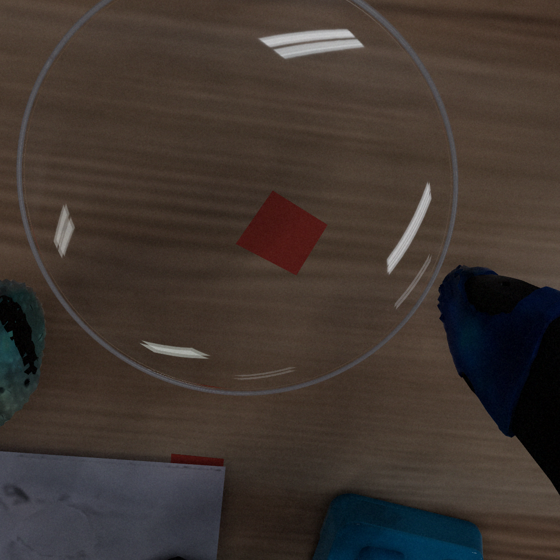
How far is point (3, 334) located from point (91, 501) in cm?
11.2

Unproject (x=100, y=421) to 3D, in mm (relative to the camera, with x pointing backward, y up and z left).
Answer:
(-182, -49, 62)

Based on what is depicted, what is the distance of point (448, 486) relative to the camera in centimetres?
19.2

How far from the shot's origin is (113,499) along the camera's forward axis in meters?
0.190

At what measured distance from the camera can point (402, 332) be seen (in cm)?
17.1

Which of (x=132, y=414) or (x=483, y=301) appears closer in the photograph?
(x=483, y=301)

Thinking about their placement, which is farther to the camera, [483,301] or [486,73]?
[486,73]

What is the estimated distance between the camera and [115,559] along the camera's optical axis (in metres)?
0.200

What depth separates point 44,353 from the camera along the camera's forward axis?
17.3cm

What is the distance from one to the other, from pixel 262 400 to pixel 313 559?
70 mm

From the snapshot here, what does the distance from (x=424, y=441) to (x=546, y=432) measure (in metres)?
0.096

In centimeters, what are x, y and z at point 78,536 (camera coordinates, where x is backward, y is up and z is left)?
(-19.6, -9.6, 7.5)

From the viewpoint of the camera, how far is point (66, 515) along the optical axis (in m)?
0.193

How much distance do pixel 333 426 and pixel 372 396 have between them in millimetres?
18

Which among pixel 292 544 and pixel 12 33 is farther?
pixel 292 544

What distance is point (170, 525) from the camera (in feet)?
0.639

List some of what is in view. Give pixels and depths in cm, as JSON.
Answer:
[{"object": "empty clear dish", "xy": [290, 136], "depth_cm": 10.6}]

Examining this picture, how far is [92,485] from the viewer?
188 millimetres
